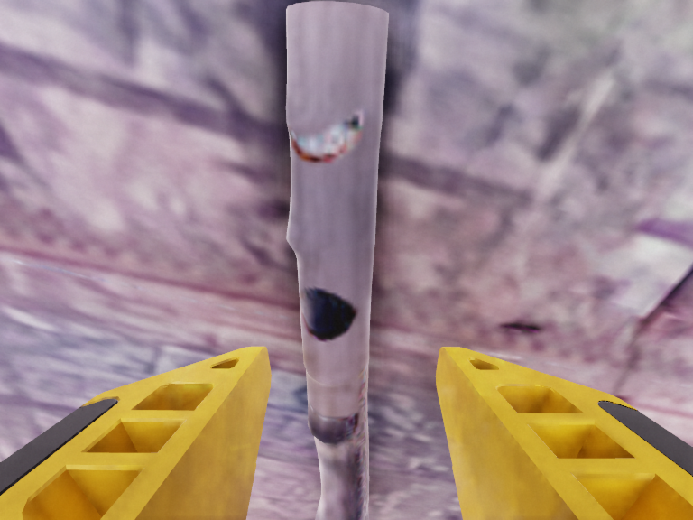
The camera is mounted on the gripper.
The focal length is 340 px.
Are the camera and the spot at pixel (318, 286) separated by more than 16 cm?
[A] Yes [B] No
B
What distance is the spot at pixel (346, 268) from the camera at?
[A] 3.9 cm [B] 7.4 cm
B
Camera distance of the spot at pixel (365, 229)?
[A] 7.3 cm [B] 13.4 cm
A
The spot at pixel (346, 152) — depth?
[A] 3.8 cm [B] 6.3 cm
B
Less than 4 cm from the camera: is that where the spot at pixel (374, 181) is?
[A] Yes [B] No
B
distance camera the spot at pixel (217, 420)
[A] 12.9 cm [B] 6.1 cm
B
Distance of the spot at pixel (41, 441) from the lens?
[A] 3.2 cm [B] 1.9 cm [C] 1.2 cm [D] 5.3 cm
D
